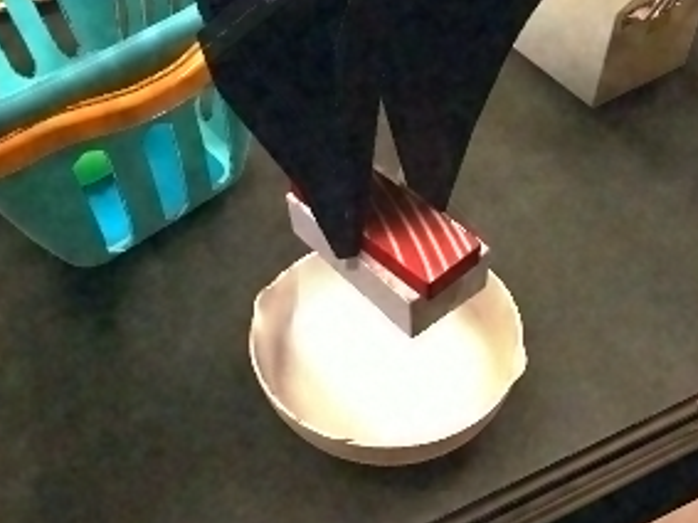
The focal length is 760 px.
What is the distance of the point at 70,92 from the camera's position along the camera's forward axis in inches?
11.39

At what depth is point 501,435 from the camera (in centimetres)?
32.3

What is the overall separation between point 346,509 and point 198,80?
7.22 inches

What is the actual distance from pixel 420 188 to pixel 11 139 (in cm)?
15.2

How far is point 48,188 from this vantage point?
0.326m

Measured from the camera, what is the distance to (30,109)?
11.17 inches

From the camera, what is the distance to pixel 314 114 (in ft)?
0.774

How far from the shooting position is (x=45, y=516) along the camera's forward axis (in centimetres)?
31.6

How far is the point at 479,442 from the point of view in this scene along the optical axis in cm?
32.2

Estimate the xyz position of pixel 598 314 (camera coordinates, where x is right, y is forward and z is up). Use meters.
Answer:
(0.117, 0.358, -0.025)

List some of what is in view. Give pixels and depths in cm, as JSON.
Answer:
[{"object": "toy salmon", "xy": [418, 235], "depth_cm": 24.9}, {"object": "turquoise basket", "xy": [45, 117], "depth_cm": 28.9}]

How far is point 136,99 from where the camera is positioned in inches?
11.46

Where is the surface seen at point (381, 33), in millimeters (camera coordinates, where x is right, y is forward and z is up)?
(8, 194, 58)
